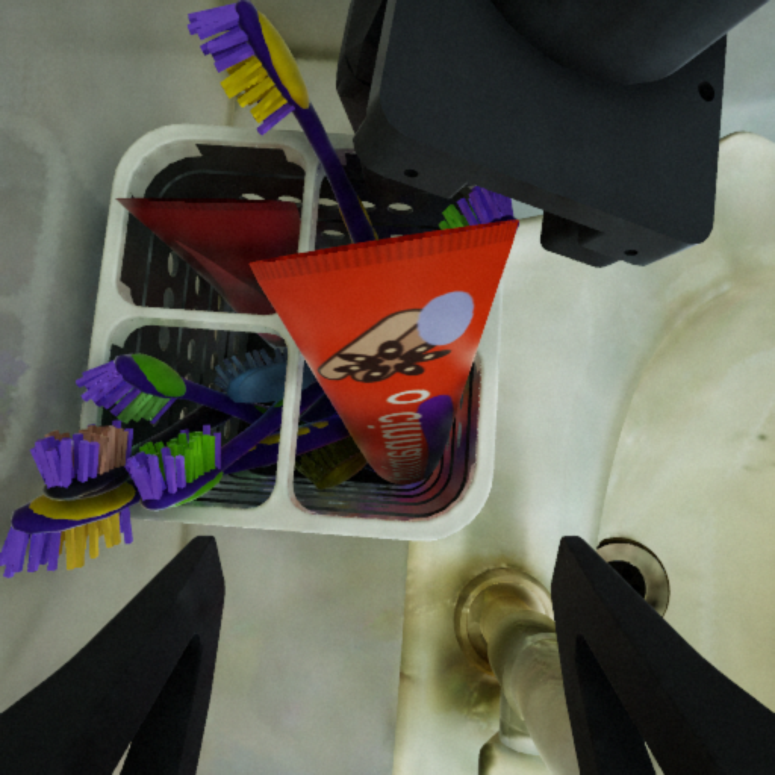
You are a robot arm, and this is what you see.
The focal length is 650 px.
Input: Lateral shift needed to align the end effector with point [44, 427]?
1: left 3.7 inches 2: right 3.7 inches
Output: 1
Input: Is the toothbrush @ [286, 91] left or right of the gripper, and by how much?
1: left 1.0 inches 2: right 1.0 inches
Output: 1
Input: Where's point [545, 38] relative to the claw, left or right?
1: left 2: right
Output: 2
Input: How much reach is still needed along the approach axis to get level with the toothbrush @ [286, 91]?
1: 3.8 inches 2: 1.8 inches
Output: 1
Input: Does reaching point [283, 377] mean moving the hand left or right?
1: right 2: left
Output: 2
